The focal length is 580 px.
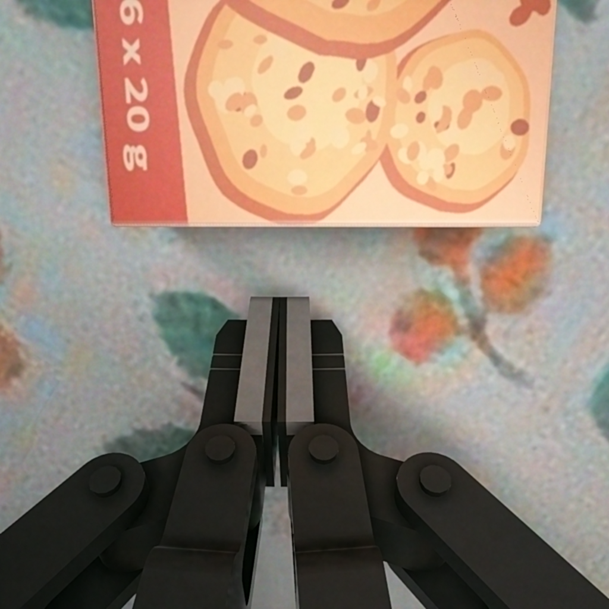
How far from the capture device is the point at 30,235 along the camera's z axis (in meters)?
0.168

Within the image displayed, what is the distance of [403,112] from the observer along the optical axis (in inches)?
4.51

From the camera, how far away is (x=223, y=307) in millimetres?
171

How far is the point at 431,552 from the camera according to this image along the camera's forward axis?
97 millimetres

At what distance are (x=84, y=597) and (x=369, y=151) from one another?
0.097 meters

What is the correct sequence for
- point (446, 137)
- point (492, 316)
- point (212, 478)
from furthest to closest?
point (492, 316) > point (446, 137) > point (212, 478)

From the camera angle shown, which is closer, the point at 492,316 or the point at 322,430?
the point at 322,430

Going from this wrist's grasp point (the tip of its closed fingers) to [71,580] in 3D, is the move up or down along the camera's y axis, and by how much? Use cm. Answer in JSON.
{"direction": "down", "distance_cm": 3.2}

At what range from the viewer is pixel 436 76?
0.113 metres

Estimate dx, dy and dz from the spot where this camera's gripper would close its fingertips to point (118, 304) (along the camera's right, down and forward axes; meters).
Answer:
(-0.050, -0.009, 0.038)

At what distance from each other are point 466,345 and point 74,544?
0.121 meters

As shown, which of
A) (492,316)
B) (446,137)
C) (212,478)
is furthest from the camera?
(492,316)

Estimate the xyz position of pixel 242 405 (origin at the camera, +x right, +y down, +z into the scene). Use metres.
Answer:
(-0.012, 0.019, 0.107)

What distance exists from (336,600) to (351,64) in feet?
0.308

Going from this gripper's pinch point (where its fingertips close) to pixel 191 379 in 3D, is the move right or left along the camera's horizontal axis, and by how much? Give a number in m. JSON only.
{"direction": "left", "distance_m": 0.029}

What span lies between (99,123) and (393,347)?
0.106 metres

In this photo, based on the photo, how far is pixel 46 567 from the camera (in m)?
0.084

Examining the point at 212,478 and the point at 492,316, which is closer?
the point at 212,478

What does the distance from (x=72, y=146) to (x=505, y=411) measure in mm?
149

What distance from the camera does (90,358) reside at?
175 mm

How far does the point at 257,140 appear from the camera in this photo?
0.381 feet

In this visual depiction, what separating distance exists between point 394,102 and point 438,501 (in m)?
0.075

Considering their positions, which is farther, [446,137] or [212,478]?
[446,137]

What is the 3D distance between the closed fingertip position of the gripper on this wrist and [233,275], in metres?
0.042

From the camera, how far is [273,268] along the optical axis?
6.62 inches

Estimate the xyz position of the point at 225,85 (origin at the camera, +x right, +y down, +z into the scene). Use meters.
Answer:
(-0.016, -0.043, 0.114)

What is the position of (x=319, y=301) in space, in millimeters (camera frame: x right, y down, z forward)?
(4, -1, 170)
